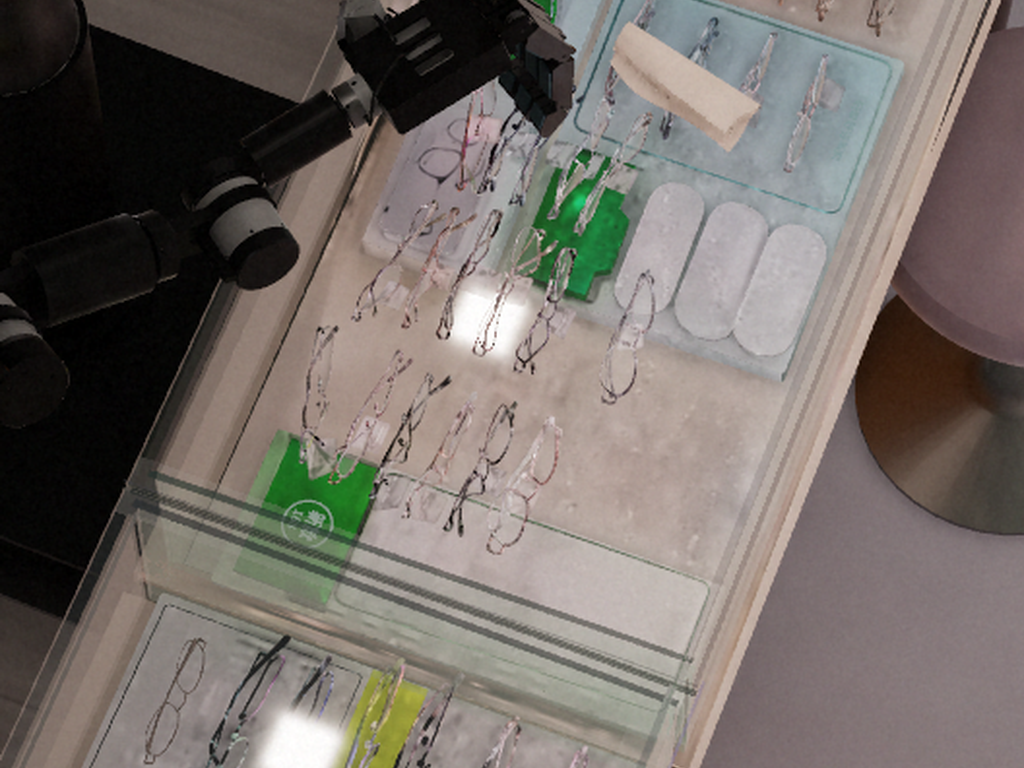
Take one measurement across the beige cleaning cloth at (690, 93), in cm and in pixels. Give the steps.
Real size ~ 14.6 cm
Opposite edges: (615, 46), (744, 128)
Size in pixels = sqrt((744 - 615)**2 + (128 - 46)**2) = 153 px
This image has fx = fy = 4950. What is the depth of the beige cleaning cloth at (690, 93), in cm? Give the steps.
Distance = focal length * real size / size in pixels = 4950 * 14.6 / 153 = 472.4 cm
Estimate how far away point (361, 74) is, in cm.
442.1
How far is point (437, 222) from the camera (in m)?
4.527
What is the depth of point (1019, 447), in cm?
545.6
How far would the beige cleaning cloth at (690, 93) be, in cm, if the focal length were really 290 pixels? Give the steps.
Distance = focal length * real size / size in pixels = 290 * 14.6 / 153 = 27.7 cm
